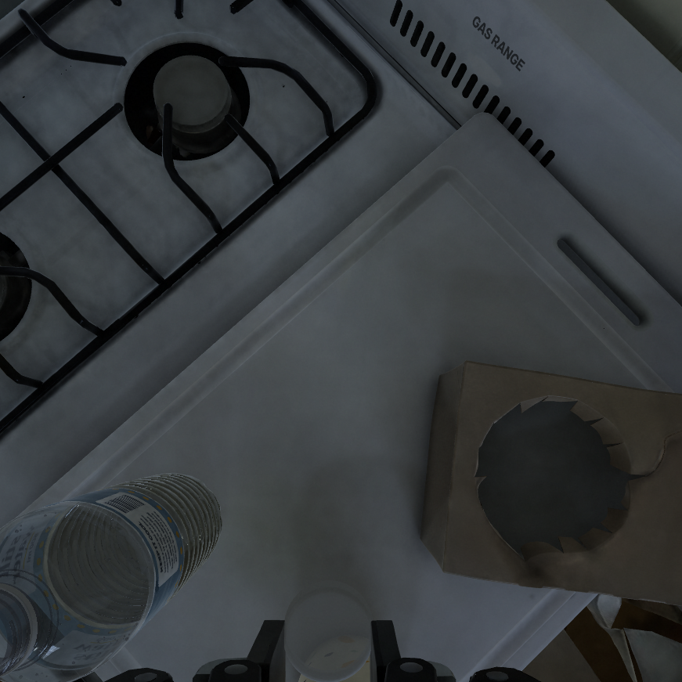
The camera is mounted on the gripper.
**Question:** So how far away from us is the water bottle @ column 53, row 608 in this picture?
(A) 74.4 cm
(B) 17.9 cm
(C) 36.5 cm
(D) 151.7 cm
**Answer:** (B) 17.9 cm

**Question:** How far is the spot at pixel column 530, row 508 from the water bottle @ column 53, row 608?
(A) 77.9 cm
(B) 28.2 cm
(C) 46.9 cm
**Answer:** (B) 28.2 cm

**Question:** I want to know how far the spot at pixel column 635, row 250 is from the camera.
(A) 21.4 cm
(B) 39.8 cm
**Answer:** (B) 39.8 cm

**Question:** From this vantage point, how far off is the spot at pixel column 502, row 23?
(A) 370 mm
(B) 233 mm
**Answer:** (A) 370 mm

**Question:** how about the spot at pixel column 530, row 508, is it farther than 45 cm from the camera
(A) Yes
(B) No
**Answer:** (B) No

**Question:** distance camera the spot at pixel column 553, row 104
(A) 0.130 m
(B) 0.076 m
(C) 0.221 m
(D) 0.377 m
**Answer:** (D) 0.377 m

